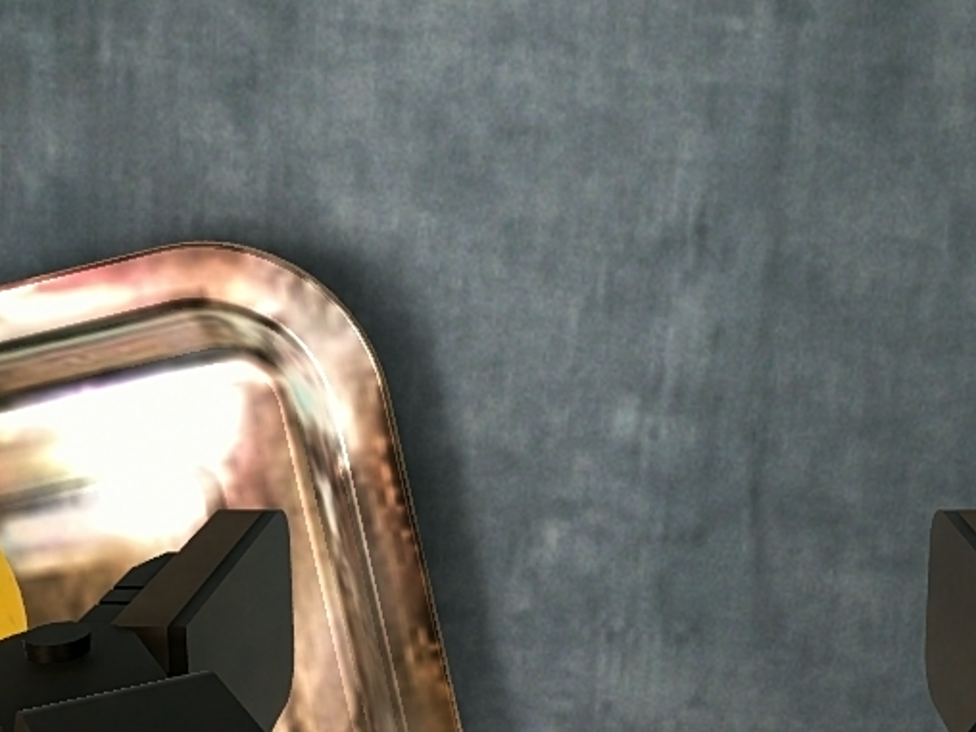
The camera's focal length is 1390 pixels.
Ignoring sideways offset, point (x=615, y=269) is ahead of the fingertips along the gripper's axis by 11.7 cm.
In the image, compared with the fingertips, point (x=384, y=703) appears lower.
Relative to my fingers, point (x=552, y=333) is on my left.
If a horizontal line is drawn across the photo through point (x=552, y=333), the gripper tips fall below it.
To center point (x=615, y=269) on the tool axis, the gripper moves 0.2 cm to the right and 2.2 cm up.
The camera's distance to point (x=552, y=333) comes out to 26.8 cm.
